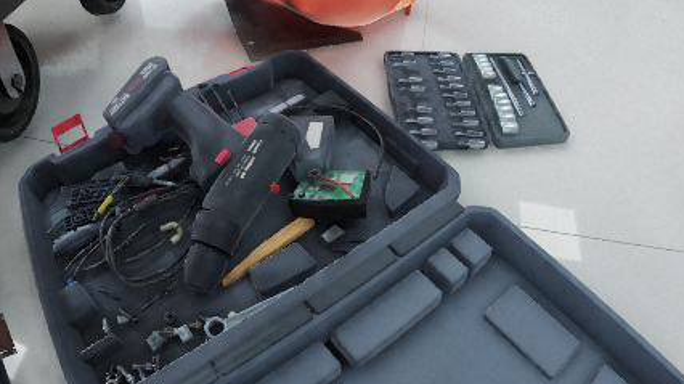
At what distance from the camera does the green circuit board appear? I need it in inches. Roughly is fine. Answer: 17
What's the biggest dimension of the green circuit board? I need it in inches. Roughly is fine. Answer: 3
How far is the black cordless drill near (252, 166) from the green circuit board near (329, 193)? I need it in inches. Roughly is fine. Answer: 3
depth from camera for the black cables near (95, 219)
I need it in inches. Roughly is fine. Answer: 16
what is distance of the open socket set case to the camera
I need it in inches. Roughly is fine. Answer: 22
